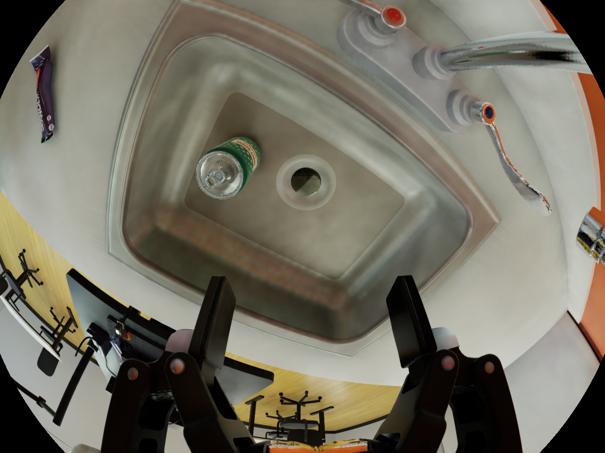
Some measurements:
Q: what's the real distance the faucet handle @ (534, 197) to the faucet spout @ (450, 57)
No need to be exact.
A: 0.14 meters
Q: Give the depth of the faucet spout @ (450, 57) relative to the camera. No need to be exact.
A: 0.09 meters
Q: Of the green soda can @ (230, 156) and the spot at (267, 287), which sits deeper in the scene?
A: The spot at (267, 287)
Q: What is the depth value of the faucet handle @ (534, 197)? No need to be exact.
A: 0.12 meters
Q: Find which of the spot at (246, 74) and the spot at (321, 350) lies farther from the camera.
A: The spot at (321, 350)
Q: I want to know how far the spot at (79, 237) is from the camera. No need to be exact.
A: 0.25 meters
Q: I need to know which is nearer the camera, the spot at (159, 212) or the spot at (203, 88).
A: The spot at (203, 88)
